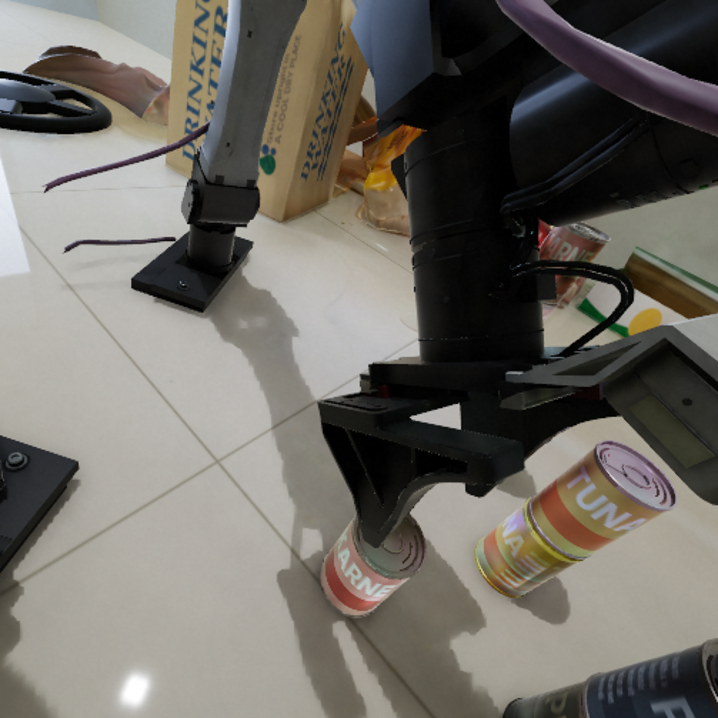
How far away does the black wheel located at (3,97) sit from the point where this was shot, in cm?

74.2

Which is the closer of the two, the spot at pixel (438,216) or the spot at pixel (690,316)?

spot at pixel (438,216)

So how far away from us is the small yellow label can located at (497,555) in this picture, in cm?

35.7

The spot at pixel (241,53) is how far from the camera, in cm?

34.5

From this vantage point, how far off is the spot at pixel (645,411), in cm?

12.8

From this vantage point, how far off is the spot at pixel (100,64), in cm?

103.4

Now determine: the spot at pixel (388,40) or the spot at pixel (577,534), which is farther from the camera?

spot at pixel (577,534)

